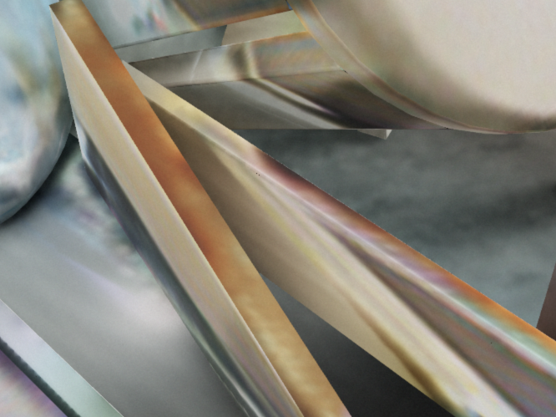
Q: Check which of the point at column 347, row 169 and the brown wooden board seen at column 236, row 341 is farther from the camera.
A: the point at column 347, row 169
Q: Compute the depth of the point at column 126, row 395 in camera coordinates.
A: around 0.391 m
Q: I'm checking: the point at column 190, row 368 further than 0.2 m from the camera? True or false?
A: true
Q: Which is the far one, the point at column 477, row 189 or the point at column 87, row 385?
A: the point at column 477, row 189
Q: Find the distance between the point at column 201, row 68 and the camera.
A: around 0.504 m
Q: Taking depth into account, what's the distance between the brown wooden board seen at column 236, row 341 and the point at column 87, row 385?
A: around 0.054 m
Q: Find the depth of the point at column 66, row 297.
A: around 0.424 m
